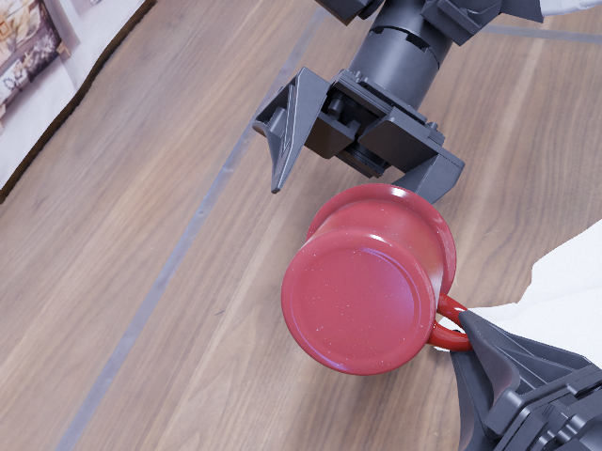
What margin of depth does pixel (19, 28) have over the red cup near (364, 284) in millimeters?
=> 458
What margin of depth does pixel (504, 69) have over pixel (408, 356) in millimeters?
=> 501
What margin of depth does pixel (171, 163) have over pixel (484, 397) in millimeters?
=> 482
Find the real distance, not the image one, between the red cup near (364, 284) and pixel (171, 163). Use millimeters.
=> 520
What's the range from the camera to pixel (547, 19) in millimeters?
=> 1047
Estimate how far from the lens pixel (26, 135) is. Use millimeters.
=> 979
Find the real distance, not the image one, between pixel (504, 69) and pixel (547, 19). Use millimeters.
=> 100
